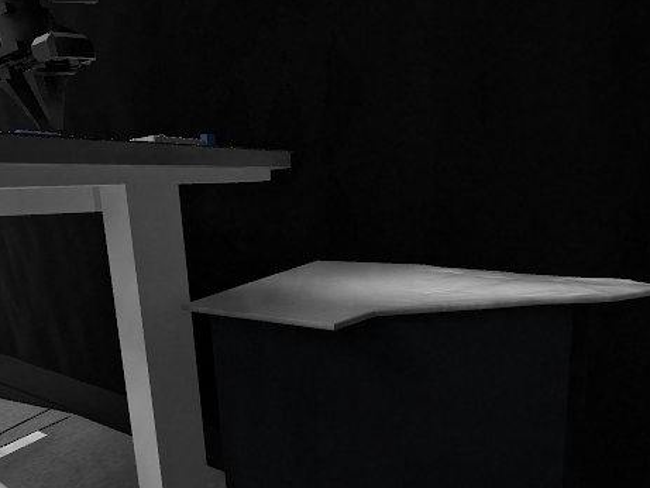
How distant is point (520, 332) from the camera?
533 mm

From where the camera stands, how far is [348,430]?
20.51 inches

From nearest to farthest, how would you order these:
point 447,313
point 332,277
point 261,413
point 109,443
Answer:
point 447,313, point 261,413, point 332,277, point 109,443

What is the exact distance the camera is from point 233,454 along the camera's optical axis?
23.26 inches

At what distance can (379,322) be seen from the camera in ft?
1.675

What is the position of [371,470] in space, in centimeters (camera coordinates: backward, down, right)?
(-53.0, 27.5, 5.5)

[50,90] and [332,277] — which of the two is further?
[332,277]

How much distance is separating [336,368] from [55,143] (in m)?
0.372

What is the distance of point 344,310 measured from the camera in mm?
502

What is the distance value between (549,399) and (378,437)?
0.207 m

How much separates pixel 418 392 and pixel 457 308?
110 millimetres

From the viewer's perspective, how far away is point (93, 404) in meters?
1.679

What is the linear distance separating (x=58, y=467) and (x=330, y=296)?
1286 millimetres

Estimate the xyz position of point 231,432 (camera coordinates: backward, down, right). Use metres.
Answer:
(-0.586, 0.259, -0.128)

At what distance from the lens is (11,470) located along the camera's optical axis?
1278 mm

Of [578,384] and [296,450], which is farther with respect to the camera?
[578,384]

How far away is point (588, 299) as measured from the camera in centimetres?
52.6

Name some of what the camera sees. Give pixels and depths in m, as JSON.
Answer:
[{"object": "irregular flat sheet", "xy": [425, 291], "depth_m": 0.581}]
